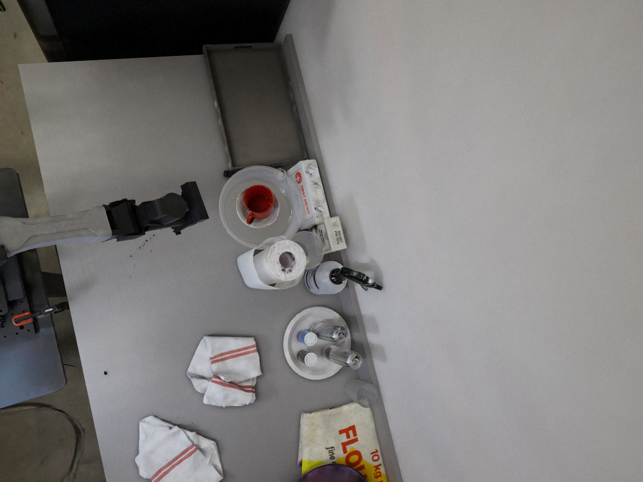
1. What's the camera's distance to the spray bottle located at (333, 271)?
I'd say 1.23 m.
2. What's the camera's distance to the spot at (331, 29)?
I'd say 1.12 m.
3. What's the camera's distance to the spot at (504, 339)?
I'd say 0.76 m.
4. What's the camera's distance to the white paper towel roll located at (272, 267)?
I'd say 1.07 m.
